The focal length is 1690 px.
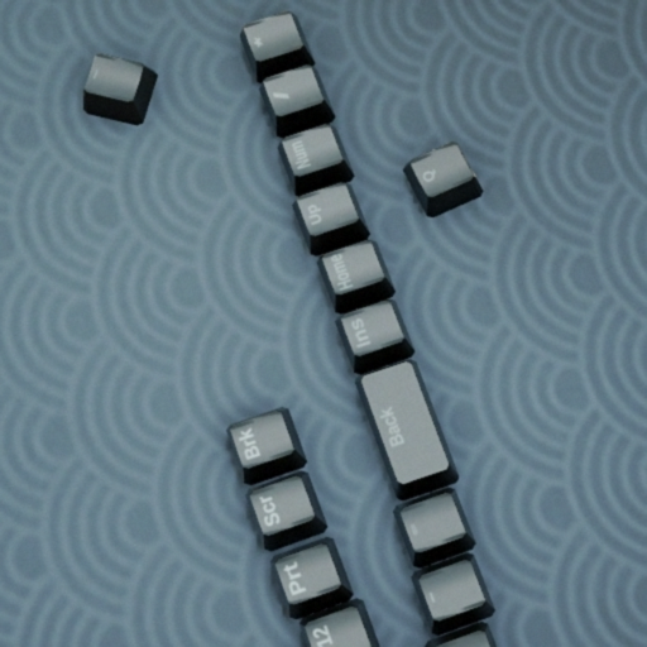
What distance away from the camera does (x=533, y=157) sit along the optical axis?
0.484 metres

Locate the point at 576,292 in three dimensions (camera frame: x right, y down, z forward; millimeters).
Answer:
(71, -9, 473)

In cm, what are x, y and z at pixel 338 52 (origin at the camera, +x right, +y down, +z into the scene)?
(0.4, -7.9, 49.4)

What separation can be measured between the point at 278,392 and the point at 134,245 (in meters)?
0.059

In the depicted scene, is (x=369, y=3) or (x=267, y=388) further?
(x=369, y=3)

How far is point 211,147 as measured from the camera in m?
0.485

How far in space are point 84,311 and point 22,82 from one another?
7.3 centimetres

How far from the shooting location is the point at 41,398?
0.463m

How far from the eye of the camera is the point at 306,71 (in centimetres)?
48.2

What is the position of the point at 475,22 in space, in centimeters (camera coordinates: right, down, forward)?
(4.5, -8.9, 49.7)

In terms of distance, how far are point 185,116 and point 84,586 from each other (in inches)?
5.42

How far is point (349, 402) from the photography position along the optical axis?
0.463 meters

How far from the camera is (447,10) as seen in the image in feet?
1.634

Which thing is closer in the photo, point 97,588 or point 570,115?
point 97,588

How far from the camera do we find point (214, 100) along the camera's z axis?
489 millimetres

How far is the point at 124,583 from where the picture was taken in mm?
449

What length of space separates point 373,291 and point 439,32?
0.278ft

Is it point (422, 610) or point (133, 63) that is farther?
point (133, 63)

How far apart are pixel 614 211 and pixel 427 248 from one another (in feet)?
0.179

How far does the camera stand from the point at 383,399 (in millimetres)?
454

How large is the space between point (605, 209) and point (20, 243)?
166 millimetres
